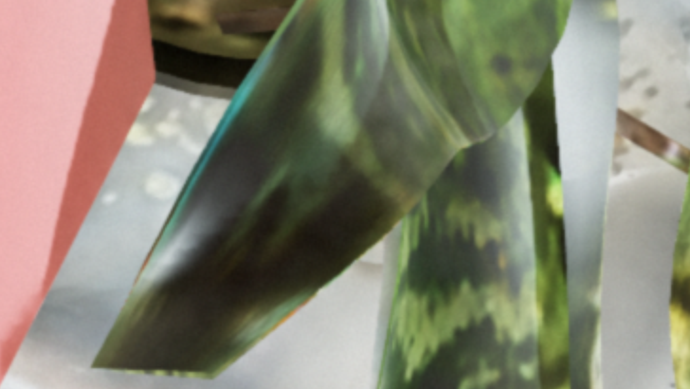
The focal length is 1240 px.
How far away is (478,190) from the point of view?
199 mm

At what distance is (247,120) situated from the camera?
7.6 cm

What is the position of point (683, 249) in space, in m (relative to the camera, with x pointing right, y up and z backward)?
(0.051, -0.008, -0.186)

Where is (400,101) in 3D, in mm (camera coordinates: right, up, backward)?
(5, 7, -100)

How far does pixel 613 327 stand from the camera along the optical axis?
59.2 cm

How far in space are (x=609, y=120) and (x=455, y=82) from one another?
0.417ft

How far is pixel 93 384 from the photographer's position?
56.5 centimetres

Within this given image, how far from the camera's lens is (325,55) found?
0.270 ft

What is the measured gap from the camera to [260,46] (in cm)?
28.9

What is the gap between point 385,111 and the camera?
94mm

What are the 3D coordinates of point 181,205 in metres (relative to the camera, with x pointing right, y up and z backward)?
(-0.009, -0.001, -0.073)

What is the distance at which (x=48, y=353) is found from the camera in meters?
0.554

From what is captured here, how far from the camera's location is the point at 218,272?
7.4cm
